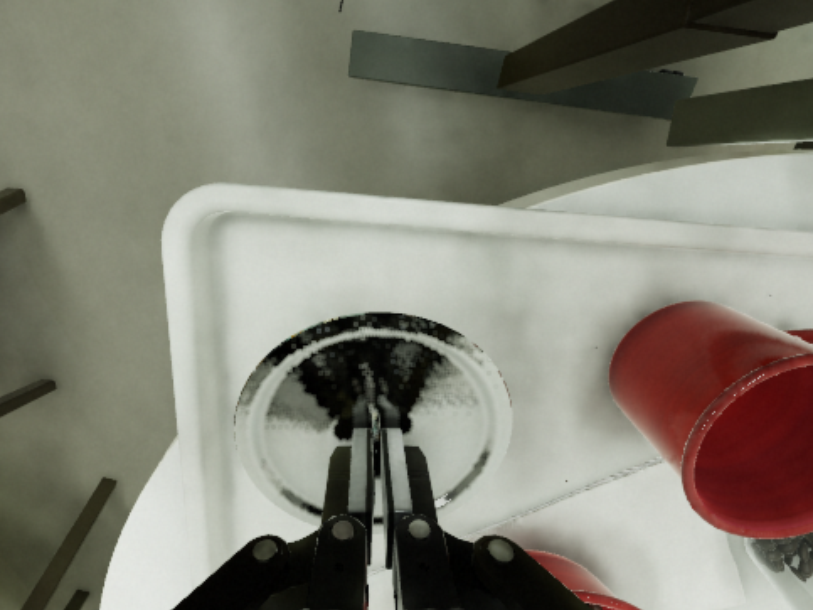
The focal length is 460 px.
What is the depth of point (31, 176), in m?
0.925
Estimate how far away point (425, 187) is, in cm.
93.9
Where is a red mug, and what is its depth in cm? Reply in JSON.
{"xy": [800, 464], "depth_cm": 21.9}
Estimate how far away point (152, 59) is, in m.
0.851
